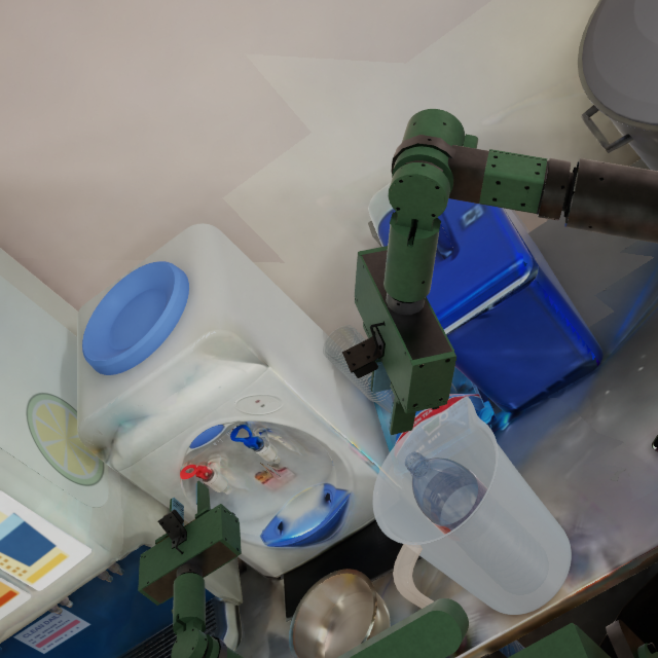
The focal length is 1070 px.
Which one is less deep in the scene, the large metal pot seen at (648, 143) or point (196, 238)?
The large metal pot seen at (648, 143) is in front.
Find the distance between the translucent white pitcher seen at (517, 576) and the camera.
It's about 1.48 m away.
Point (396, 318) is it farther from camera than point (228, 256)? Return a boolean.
false
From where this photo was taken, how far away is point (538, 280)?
Point (538, 280) sits about 1.61 m away.
